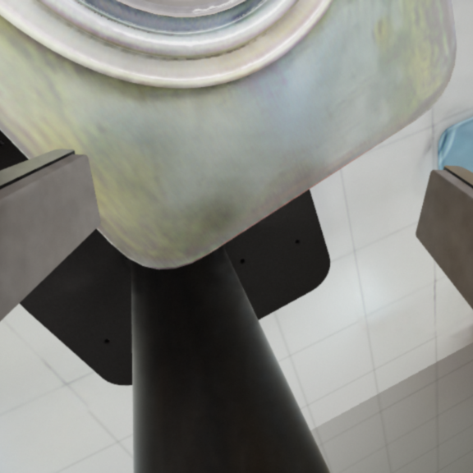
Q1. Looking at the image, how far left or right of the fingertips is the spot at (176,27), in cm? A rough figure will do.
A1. Left by 3 centimeters.

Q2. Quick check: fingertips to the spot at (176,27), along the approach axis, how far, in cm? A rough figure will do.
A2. 5 centimeters.

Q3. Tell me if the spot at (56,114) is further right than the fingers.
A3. No.

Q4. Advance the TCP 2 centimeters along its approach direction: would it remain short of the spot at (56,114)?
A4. Yes.

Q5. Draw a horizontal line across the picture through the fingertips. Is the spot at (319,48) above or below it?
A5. Above.

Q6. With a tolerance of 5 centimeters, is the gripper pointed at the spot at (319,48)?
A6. Yes.

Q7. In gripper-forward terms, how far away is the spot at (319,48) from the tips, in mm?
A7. 82 millimeters.

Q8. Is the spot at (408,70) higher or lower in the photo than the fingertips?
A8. Higher.

